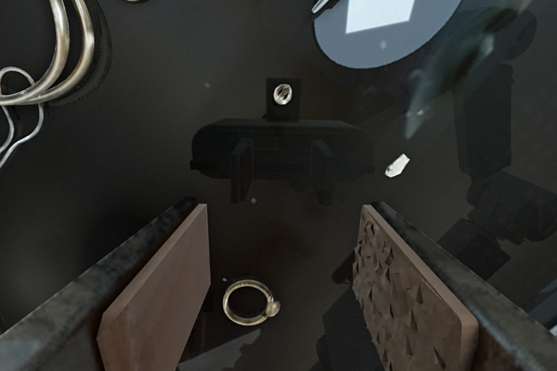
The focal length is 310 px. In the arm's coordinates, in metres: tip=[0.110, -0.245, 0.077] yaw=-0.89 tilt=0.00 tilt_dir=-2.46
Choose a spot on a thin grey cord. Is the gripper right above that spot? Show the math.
Thin grey cord: pixel (0, 164)
Where the gripper would land: (281, 203)
Error right in the image ~ -0.111 m
Error up in the image ~ 0.013 m
Image right, in the arm's axes = (cos(yaw), sin(yaw)) = (cos(-0.89), sin(-0.89)) = (0.629, -0.777)
Image up, in the arm's axes = (-sin(yaw), cos(yaw)) = (0.777, 0.629)
Move = error right * image right + error up * image up = -0.111 * (0.629, -0.777) + 0.013 * (0.777, 0.629) = (-0.060, 0.094) m
Target = tip + move = (0.110, -0.245) + (-0.060, 0.094) = (0.050, -0.151) m
Distance to move = sqrt((-0.060)**2 + 0.094**2) = 0.112 m
Lined up (within 0.02 m)? 0.112 >= 0.02, so no
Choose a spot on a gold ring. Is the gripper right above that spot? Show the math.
Gold ring: pixel (268, 313)
Where the gripper would land: (281, 203)
Error right in the image ~ -0.005 m
Error up in the image ~ -0.047 m
Image right, in the arm's axes = (cos(yaw), sin(yaw)) = (cos(-0.89), sin(-0.89)) = (0.629, -0.777)
Image up, in the arm's axes = (-sin(yaw), cos(yaw)) = (0.777, 0.629)
Move = error right * image right + error up * image up = -0.005 * (0.629, -0.777) + (-0.047) * (0.777, 0.629) = (-0.040, -0.026) m
Target = tip + move = (0.110, -0.245) + (-0.040, -0.026) = (0.070, -0.271) m
Distance to move = sqrt((-0.040)**2 + (-0.026)**2) = 0.048 m
Lined up (within 0.02 m)? 0.048 >= 0.02, so no
